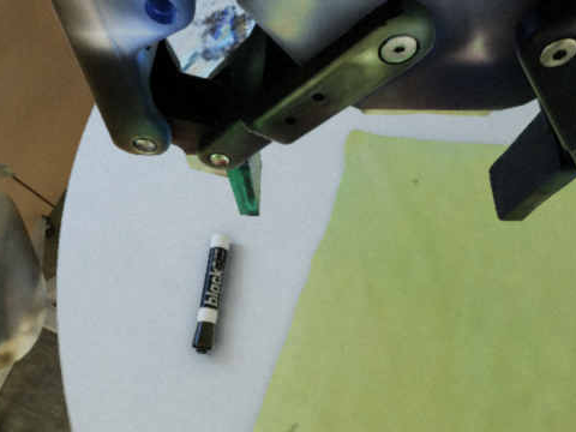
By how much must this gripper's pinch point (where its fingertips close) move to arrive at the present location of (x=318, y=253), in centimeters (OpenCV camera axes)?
(-0.2, 4.0, 25.6)

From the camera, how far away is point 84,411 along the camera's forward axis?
0.403m

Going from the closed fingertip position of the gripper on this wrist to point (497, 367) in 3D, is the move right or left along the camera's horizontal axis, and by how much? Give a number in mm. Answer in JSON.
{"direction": "right", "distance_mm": 135}

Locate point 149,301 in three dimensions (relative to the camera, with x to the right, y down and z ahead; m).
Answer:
(-0.145, 0.090, 0.444)

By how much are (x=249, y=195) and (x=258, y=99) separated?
1.92 inches

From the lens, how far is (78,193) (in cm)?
54.1

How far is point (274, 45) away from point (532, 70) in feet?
0.175

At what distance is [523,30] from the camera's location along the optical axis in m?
0.070

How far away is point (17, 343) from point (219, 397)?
1.874 ft

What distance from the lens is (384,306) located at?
0.385 m

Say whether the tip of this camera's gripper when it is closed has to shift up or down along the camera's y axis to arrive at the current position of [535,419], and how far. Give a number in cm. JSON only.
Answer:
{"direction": "down", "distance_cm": 15.4}

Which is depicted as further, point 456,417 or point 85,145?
point 85,145

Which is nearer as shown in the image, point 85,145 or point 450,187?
point 450,187

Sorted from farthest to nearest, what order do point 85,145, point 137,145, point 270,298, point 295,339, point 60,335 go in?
point 85,145
point 60,335
point 270,298
point 295,339
point 137,145

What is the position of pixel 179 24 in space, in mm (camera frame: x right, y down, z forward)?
(-18, -32, 72)

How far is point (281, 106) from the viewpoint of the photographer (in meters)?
0.084

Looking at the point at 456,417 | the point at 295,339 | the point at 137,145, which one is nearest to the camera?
the point at 137,145

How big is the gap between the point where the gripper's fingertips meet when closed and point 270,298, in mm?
267

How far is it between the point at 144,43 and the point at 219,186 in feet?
1.392

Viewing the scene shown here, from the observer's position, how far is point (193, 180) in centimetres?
51.0

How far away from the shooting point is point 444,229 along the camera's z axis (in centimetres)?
40.8

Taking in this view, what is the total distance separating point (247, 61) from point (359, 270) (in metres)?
0.326

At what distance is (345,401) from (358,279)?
10.8cm

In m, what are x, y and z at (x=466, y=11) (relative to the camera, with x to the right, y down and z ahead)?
(0.029, -0.034, 0.071)

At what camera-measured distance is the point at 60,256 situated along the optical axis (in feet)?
1.636

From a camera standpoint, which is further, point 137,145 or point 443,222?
point 443,222

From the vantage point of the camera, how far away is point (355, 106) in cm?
9.4
